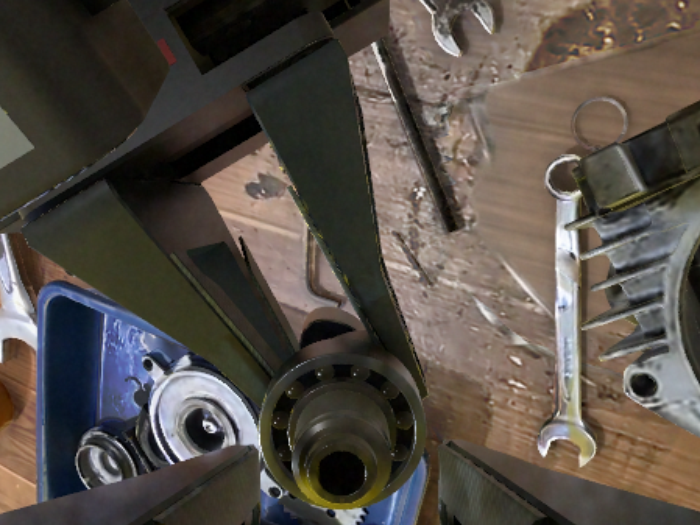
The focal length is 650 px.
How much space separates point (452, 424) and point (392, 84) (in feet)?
0.62

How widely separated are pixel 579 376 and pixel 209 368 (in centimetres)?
20.8

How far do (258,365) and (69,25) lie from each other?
3.63 inches

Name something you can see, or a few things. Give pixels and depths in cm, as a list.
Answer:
- metal shaft (332, 452): 12.1 cm
- combination wrench (569, 245): 30.7 cm
- long bolt (434, 183): 32.5 cm

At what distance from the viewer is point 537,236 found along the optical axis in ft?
1.04

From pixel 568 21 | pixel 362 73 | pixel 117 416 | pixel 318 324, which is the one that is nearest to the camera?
pixel 318 324

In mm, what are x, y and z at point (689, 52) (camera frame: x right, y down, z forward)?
(143, -89, 270)

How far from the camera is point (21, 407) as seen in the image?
1.748 ft

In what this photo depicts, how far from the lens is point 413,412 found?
5.23 inches

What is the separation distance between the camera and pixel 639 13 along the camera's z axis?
0.27 meters

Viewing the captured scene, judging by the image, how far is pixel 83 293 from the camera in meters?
0.41

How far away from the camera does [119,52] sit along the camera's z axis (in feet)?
0.24

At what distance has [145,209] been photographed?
13.3 centimetres

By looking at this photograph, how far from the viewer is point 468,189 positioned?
32.6 cm

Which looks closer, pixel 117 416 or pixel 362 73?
pixel 362 73

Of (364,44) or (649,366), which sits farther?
(649,366)

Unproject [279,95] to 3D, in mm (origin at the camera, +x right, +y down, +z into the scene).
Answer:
(-13, -31, 120)

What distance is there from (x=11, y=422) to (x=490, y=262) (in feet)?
1.43
